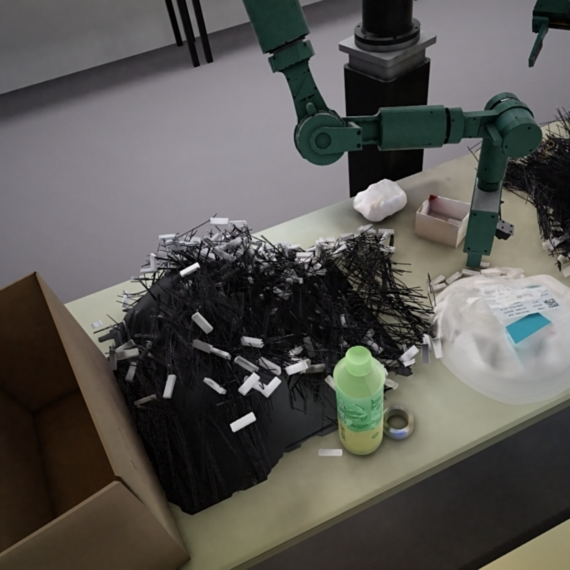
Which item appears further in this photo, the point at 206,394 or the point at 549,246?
the point at 549,246

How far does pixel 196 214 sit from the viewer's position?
2447 mm

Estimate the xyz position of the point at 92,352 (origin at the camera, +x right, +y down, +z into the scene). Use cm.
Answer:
(-29.6, 10.3, 79.4)

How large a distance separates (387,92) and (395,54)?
0.075m

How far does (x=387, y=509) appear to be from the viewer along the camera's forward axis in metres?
1.413

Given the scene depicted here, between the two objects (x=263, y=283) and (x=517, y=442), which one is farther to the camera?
(x=517, y=442)

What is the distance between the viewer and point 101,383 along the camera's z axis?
2.365 ft

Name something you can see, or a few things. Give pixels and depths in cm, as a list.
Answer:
- small open box [431,227]: 102.3 cm
- green drink bottle [362,412]: 65.5 cm

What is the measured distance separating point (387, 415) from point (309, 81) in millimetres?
488

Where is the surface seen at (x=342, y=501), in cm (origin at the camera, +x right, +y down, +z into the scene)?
(7.9, 29.9, 71.1)

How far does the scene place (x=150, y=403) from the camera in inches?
29.90

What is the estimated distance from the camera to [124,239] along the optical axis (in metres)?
2.388

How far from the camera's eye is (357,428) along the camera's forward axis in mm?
688

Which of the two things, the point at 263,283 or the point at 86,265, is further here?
the point at 86,265

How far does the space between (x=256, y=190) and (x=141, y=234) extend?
0.588 meters

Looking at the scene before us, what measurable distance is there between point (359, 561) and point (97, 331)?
0.910m

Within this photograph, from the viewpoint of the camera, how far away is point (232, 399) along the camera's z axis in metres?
0.669

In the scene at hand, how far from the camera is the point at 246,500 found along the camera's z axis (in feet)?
2.391
